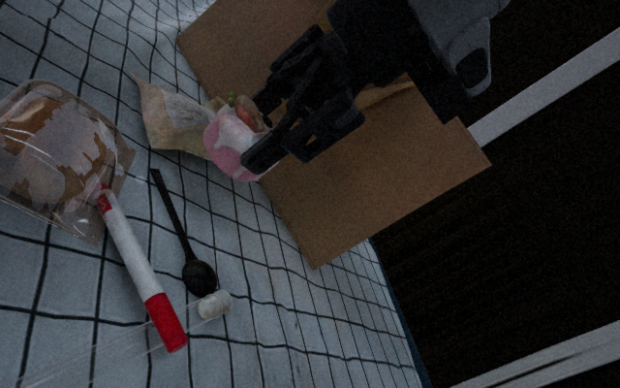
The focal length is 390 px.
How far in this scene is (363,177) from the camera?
1.641 feet

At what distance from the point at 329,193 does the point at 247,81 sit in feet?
0.65

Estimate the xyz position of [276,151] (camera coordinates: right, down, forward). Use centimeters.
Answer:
(-2.7, -3.4, 30.7)

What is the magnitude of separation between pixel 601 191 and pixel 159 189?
2.782ft

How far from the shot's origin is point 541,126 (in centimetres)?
89.3

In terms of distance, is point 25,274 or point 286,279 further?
point 286,279

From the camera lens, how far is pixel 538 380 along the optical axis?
2.498 ft

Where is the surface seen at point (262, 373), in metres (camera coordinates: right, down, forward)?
(-0.043, 0.161, 0.346)

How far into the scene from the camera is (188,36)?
0.57 metres

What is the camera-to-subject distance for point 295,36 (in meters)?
0.52

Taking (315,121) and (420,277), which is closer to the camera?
(315,121)

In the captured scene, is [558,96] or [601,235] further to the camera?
[558,96]

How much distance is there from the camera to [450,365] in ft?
2.81

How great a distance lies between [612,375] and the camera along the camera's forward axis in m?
0.70

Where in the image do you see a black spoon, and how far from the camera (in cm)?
(199, 277), 33.5 cm

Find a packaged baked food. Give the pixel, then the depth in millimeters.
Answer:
[50, 130], 251 millimeters

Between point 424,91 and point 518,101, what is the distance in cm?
72.3

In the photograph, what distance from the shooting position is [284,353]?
0.38m

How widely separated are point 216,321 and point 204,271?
0.147 ft
